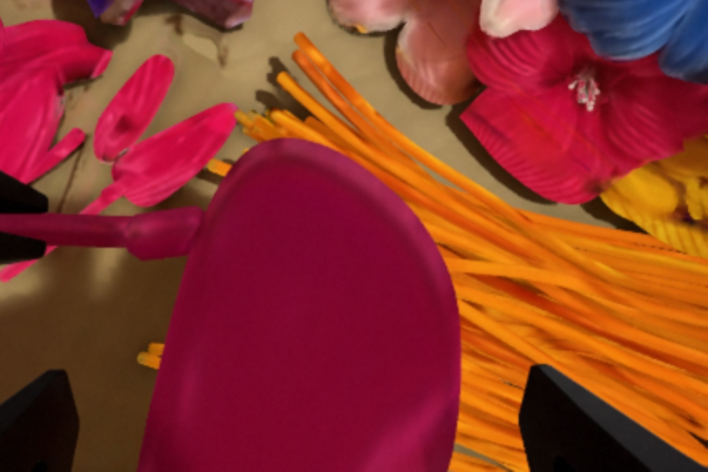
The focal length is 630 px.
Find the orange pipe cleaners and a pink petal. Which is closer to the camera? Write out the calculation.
Orange pipe cleaners: at (281, 77), depth ≈ 28.9 cm
Pink petal: at (157, 153), depth ≈ 32.4 cm
Compare the depths: 28.9 < 32.4
Closer to the camera: orange pipe cleaners
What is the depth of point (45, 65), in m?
0.31
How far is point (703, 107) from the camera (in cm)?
28.0
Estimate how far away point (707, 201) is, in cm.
31.7
